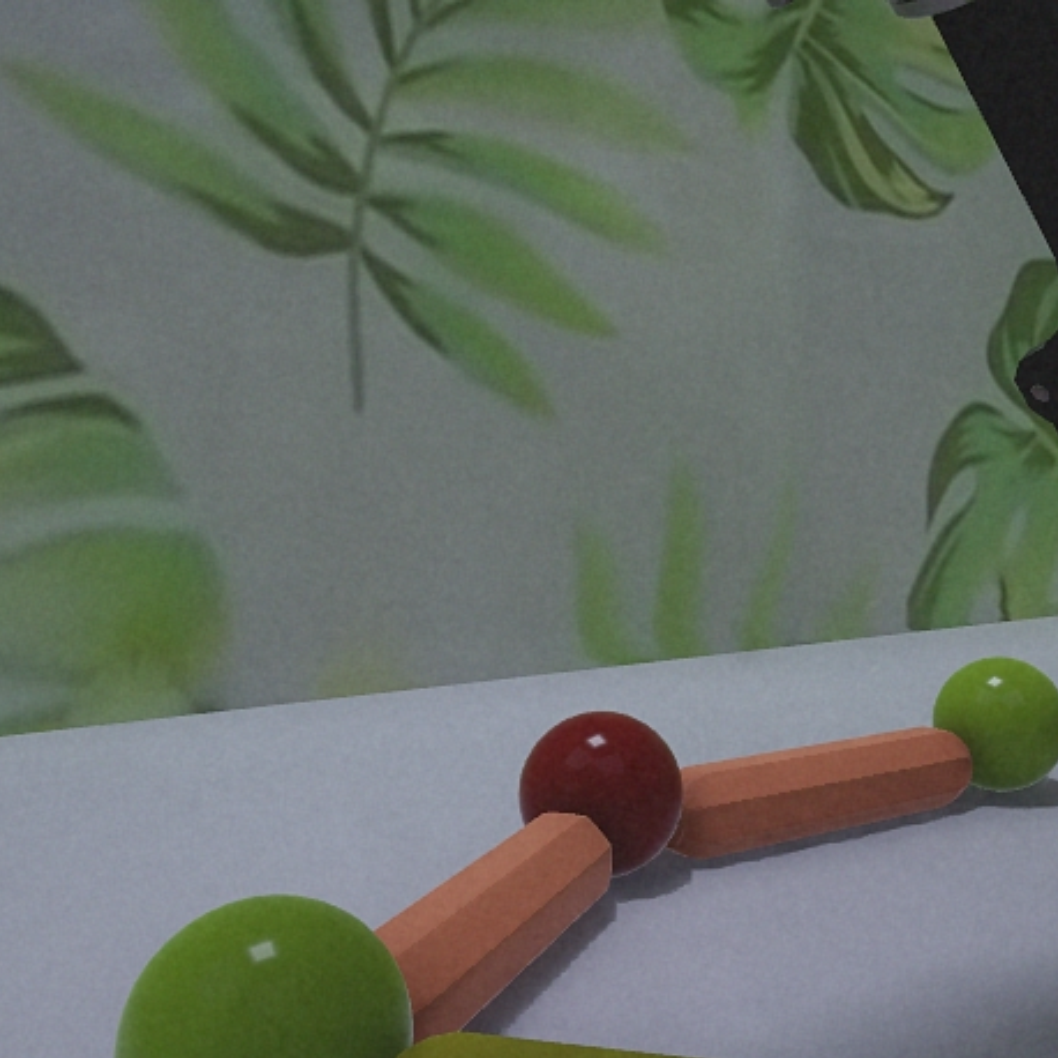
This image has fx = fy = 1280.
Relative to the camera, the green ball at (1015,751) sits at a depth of 31.1 cm.
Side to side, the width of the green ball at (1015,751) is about 2.8 cm.
